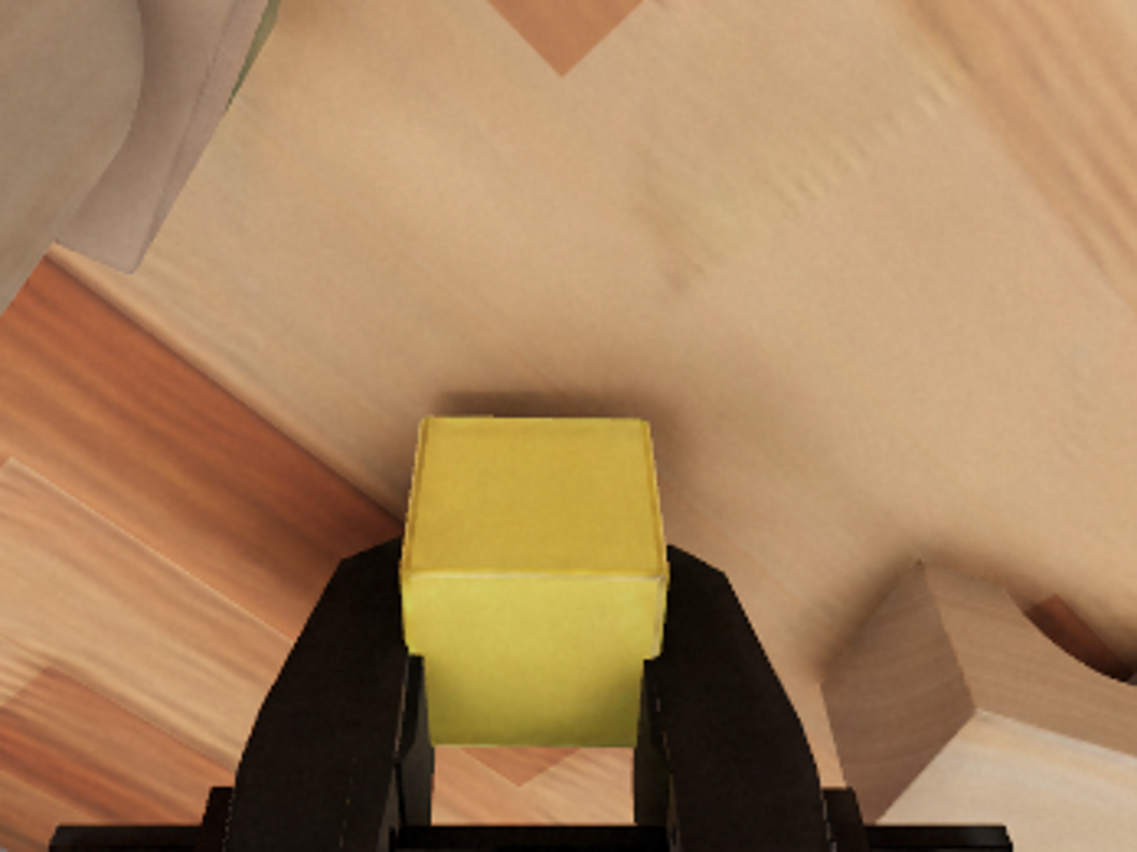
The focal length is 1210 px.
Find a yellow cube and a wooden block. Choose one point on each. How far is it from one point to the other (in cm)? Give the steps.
Yellow cube: pixel (481, 605), depth ≈ 13.1 cm
Wooden block: pixel (945, 719), depth ≈ 15.7 cm
Gap in the image plane ≈ 6.2 cm
Depth gap = 15.7 - 13.1 = 2.6 cm
Straight-line distance = √(gap in the image plane² + depth gap²) = √(6.2² + 2.6²) = 6.7 cm
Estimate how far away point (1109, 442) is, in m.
0.163
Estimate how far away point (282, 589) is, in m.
0.179
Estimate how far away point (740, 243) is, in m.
0.146
